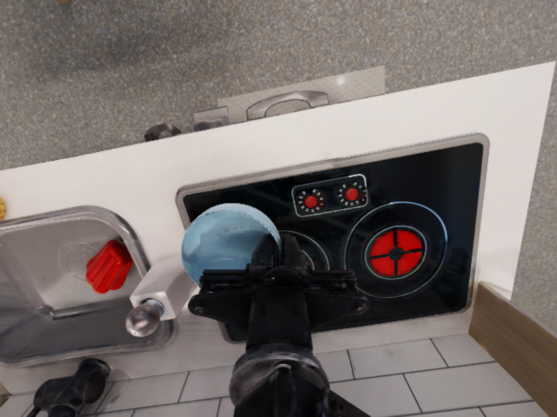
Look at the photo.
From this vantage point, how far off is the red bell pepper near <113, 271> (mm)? It's about 287 millimetres away.
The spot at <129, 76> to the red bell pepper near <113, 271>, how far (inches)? Roughly 26.0 inches in a straight line.
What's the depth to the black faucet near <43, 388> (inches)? I'd say 11.2 inches.
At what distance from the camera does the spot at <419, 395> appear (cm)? About 24.6 centimetres.
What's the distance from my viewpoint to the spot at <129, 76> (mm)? It's 693 millimetres away.
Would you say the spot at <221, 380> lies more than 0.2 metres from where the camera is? Yes.
